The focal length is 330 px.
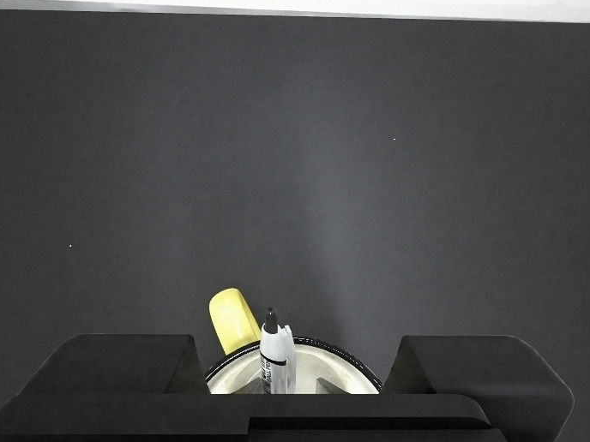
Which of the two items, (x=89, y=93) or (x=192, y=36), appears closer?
(x=89, y=93)

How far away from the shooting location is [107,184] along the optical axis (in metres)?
0.255

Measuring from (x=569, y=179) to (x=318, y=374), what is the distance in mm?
247

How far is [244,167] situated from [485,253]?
0.192 m

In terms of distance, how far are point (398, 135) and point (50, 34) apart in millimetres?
319

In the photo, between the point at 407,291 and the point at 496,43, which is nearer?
the point at 407,291

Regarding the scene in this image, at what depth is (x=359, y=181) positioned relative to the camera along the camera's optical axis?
261 mm

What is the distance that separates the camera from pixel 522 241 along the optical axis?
0.250m

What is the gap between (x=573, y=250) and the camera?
24.8 cm

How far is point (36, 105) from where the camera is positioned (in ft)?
0.900

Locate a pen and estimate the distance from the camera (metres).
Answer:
(270, 361), 0.129 metres

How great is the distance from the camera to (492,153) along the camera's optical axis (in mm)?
272

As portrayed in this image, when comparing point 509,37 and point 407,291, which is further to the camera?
point 509,37

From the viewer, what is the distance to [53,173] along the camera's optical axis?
25.6 cm

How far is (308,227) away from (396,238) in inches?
2.59

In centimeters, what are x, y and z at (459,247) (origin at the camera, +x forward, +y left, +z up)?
(24.7, -12.1, -1.9)

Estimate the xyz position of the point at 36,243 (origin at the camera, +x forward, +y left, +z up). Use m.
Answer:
(0.239, 0.186, -0.016)

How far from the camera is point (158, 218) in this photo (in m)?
0.247
